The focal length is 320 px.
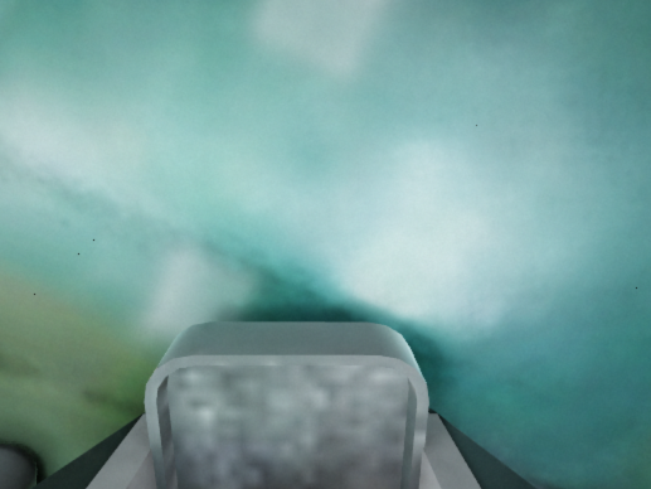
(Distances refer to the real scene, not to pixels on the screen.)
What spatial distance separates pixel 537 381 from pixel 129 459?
98 mm

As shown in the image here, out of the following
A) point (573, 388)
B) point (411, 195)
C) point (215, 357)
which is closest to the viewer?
point (215, 357)

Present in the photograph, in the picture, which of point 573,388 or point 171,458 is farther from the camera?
point 573,388

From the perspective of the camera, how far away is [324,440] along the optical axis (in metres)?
0.066

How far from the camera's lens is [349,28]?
0.063 meters

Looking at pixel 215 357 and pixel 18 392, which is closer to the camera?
pixel 215 357

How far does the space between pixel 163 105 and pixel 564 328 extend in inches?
4.49

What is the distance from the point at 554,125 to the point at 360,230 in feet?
0.164

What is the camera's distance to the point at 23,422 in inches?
3.74

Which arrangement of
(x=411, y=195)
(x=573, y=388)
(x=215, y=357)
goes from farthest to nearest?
1. (x=573, y=388)
2. (x=411, y=195)
3. (x=215, y=357)

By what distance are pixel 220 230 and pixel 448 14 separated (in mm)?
70

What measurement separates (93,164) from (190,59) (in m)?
0.033

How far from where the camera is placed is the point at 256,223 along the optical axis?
0.078 m

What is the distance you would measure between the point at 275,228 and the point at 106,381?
6.4 centimetres

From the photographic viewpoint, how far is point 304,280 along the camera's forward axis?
0.084 m

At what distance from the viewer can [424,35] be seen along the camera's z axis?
0.065 meters

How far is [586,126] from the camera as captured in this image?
0.074m

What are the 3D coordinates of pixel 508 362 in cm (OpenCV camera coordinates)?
(4.8, 2.9, 9.5)

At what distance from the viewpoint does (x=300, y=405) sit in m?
0.063

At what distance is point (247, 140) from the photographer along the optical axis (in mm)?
71

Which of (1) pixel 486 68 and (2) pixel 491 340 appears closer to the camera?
(1) pixel 486 68

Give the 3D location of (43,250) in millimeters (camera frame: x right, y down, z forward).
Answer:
(-70, 0, 77)

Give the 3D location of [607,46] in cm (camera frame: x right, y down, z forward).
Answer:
(6.1, -4.4, 6.8)
